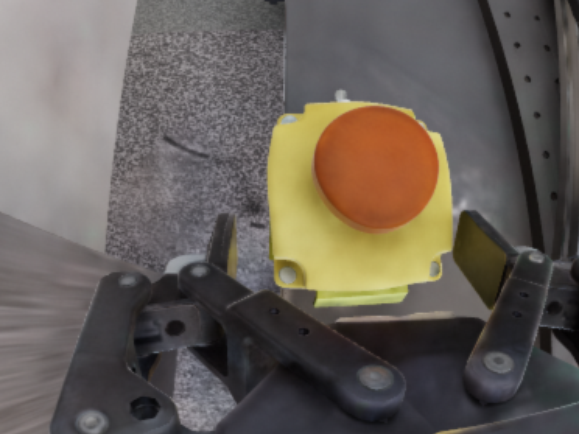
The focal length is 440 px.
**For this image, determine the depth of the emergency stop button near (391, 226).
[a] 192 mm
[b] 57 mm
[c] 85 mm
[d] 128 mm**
[d] 128 mm

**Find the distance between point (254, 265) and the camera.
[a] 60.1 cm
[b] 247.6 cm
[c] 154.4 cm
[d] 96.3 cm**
[d] 96.3 cm

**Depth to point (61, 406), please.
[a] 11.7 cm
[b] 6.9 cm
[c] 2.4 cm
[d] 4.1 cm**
[b] 6.9 cm

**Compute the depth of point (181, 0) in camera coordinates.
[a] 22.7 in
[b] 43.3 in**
[b] 43.3 in

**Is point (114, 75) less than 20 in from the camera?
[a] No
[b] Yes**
[a] No

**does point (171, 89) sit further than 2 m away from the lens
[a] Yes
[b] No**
[b] No

